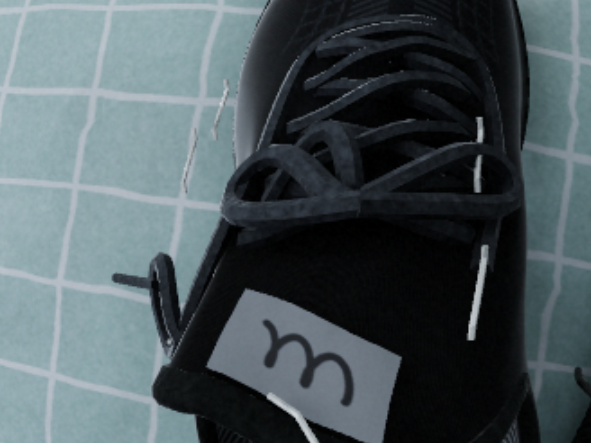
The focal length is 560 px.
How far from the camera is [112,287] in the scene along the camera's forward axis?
210 mm

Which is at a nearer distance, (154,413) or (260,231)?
(260,231)

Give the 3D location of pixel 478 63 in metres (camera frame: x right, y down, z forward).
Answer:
(0.049, -0.043, 0.142)

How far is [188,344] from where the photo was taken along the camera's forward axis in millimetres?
99

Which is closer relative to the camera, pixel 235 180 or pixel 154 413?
pixel 235 180

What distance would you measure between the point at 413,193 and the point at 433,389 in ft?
0.118

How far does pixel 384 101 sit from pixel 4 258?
0.176 m

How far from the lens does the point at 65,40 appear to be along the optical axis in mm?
221

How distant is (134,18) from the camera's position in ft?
0.713

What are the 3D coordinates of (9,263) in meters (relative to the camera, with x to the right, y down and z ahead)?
(-0.122, 0.016, 0.217)

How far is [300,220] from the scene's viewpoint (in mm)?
100

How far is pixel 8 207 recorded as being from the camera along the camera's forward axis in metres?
0.219

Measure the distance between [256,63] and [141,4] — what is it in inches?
3.53

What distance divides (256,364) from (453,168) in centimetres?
5.4

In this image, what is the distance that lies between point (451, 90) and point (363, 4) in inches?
1.83

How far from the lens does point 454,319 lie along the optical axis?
0.337 feet

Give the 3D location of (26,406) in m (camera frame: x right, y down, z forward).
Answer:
(-0.115, 0.076, 0.210)

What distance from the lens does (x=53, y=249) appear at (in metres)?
0.215

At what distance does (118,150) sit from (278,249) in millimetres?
128

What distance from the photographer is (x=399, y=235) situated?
0.357 feet
